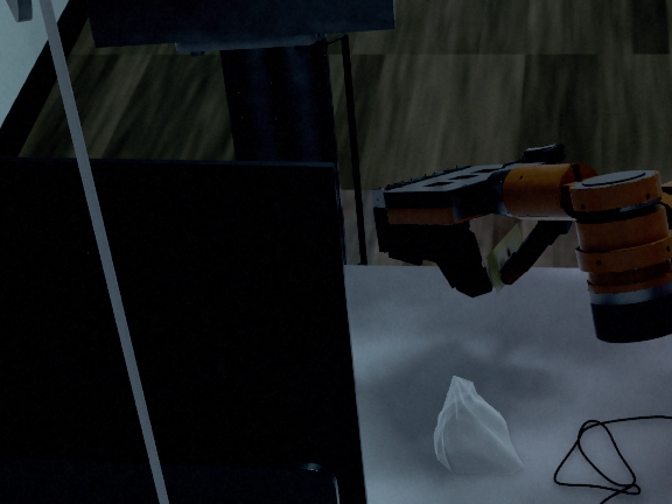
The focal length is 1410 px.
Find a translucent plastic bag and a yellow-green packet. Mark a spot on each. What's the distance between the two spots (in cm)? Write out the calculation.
Translucent plastic bag: at (489, 448), depth ≈ 142.2 cm
Yellow-green packet: at (508, 243), depth ≈ 154.9 cm
Difference in the image plane ≈ 21.1 cm
Depth difference = 154.9 − 142.2 = 12.7 cm
Straight-line distance = √(difference in the image plane² + depth difference²) = √(21.1² + 12.7²) = 24.6 cm
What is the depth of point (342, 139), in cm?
336.0
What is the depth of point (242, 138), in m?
1.92
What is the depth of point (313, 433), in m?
1.18
